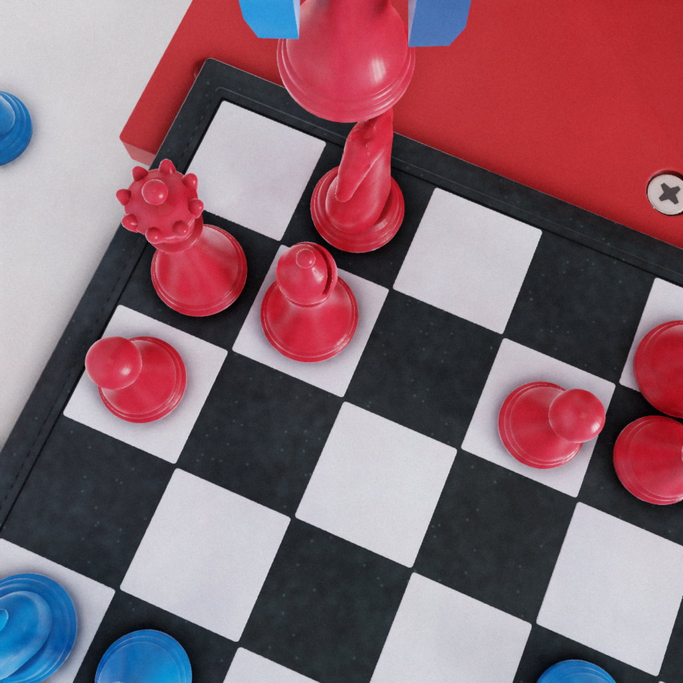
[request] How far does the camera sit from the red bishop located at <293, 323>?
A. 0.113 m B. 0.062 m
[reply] A
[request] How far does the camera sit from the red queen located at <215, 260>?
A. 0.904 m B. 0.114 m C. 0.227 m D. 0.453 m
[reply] B
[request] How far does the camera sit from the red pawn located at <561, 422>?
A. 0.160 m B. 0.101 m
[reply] B
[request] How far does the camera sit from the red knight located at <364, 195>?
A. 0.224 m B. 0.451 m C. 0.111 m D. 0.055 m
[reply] C
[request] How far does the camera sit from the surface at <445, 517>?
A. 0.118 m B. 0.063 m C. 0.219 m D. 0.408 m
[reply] A
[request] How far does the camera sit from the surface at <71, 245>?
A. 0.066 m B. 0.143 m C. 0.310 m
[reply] B
